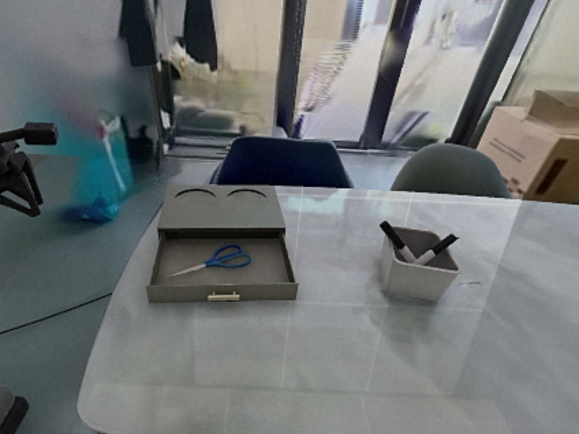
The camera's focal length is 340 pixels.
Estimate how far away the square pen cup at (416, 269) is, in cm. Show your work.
Real span ≈ 11.8 cm
Endpoints: (381, 262), (455, 277)
Span in the image = √((455 − 381)² + (277 − 262)²) = 76 px
Distance = focal length × real span ÷ span in the image = 340 × 11.8 ÷ 76 = 52.8 cm
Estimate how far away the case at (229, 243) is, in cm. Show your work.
Real span ≈ 24.2 cm
Endpoints: (158, 243), (285, 243)
Span in the image = 285 − 158 = 127 px
Distance = focal length × real span ÷ span in the image = 340 × 24.2 ÷ 127 = 64.8 cm
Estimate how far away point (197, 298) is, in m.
0.54
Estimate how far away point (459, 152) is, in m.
0.97
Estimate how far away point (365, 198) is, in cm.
84.7
